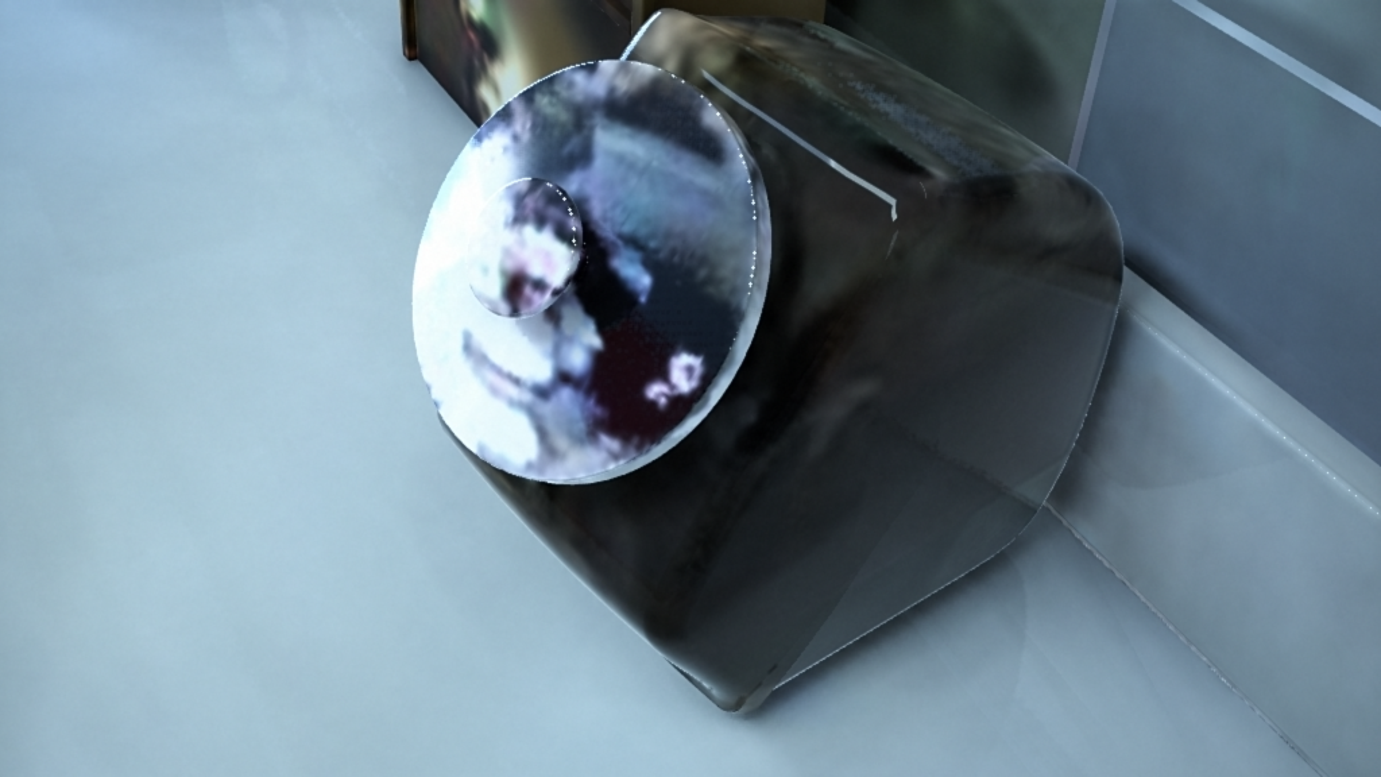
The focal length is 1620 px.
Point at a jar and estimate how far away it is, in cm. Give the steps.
Location: (781, 215)
Opposite edges: (550, 551), (961, 97)
Apparent size = sqrt((961 - 550)**2 + (551 - 97)**2) = 612 px
Real size ~ 19.1 cm
Distance from the camera = focal length * real size / apparent size = 1620 * 19.1 / 612 = 50.6 cm
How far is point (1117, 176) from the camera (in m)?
0.567
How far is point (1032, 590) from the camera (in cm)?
59.5
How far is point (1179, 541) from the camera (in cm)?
56.6
